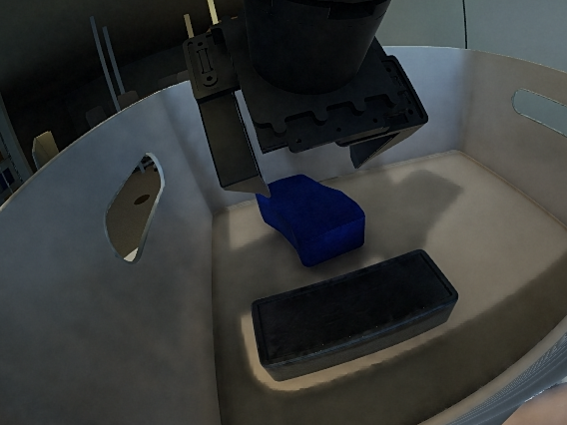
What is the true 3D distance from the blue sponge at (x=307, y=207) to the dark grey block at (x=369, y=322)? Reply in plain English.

Measured in 3D, the distance from the blue sponge at (x=307, y=207) to the dark grey block at (x=369, y=322) is 122 millimeters.

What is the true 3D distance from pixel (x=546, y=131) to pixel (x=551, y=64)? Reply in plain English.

Measured in 3D, the distance from pixel (x=546, y=131) to pixel (x=551, y=64) is 479 millimeters.

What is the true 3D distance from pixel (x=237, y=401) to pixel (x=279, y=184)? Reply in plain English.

Measured in 3D, the distance from pixel (x=237, y=401) to pixel (x=279, y=184) is 207 millimeters.

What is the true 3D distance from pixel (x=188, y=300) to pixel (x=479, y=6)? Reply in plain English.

Measured in 3D, the distance from pixel (x=188, y=300) to pixel (x=479, y=6) is 906 millimeters.

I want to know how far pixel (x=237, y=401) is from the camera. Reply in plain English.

From the viewpoint of this photo, pixel (x=237, y=401) is 135 millimeters away.

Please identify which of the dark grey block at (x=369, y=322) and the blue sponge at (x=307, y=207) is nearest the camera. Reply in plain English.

Comparing how far the dark grey block at (x=369, y=322) and the blue sponge at (x=307, y=207) are from the camera, the nearer is the dark grey block.

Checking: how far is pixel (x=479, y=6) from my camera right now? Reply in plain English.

The camera sees pixel (x=479, y=6) at a depth of 435 millimeters.

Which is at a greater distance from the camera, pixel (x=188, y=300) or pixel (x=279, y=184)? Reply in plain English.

Of the two, pixel (x=188, y=300) and pixel (x=279, y=184), the farther is pixel (x=279, y=184).

